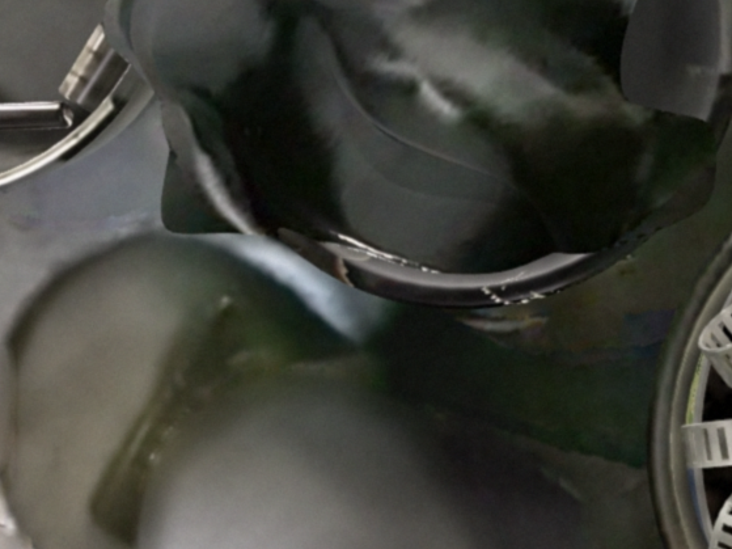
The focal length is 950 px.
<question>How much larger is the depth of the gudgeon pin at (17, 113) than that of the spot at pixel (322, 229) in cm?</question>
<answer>10.7</answer>
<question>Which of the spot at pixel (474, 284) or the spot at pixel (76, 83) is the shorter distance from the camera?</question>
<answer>spot at pixel (474, 284)</answer>
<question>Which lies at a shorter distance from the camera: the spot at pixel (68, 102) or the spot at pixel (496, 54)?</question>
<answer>spot at pixel (496, 54)</answer>
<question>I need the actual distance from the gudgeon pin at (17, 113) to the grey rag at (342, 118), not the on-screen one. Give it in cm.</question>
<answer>19.3</answer>
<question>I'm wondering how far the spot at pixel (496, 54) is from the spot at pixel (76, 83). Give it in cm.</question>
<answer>21.5</answer>
